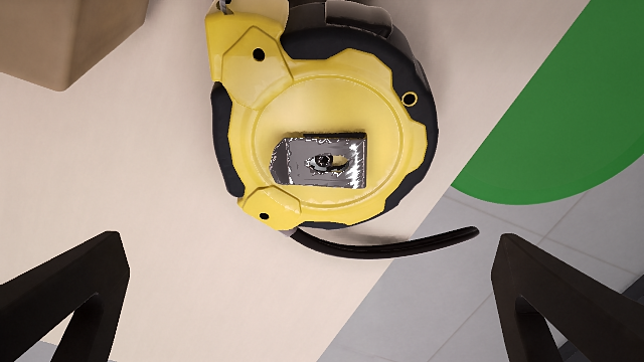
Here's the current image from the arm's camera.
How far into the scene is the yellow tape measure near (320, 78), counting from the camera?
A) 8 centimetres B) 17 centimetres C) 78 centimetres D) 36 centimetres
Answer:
B
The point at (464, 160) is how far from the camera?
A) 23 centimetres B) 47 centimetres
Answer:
A
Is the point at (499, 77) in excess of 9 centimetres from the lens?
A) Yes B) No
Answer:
A
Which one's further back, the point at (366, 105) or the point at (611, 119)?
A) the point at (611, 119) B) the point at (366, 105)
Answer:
A
